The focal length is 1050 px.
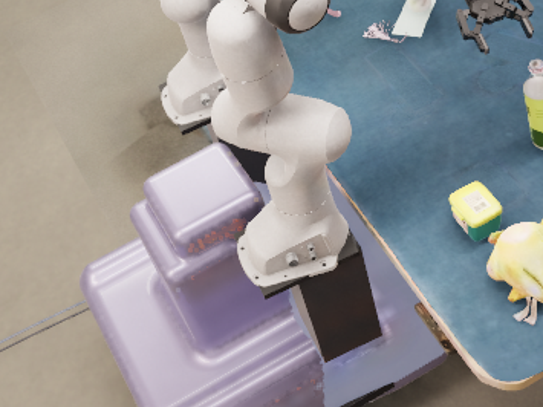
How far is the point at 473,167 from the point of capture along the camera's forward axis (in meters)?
2.11

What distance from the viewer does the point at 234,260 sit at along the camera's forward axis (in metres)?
2.21

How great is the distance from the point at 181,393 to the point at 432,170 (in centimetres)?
75.1

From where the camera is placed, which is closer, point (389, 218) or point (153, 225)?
point (389, 218)

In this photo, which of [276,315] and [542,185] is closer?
[542,185]

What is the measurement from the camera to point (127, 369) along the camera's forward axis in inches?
95.18

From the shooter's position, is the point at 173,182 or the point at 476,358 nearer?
the point at 476,358

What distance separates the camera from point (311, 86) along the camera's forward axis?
2.34 meters

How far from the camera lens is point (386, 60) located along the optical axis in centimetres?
234.6

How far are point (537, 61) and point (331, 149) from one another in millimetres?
481

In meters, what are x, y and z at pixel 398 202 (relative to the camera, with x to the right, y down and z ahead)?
(0.254, -0.002, 2.092)

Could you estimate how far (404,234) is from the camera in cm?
204.0

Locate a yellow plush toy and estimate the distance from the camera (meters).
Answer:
(531, 271), 1.836 meters

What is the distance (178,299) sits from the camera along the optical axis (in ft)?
7.28

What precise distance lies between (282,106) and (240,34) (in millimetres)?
235

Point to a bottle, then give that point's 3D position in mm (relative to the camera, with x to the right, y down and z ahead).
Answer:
(542,97), at (512, -201, 1977)

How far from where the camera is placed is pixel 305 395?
2352 millimetres

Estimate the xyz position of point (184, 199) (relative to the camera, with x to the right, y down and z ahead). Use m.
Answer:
(-0.181, -0.008, 2.175)

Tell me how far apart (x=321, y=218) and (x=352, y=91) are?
1.479ft

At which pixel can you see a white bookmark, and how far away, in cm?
(404, 23), 240.4 cm
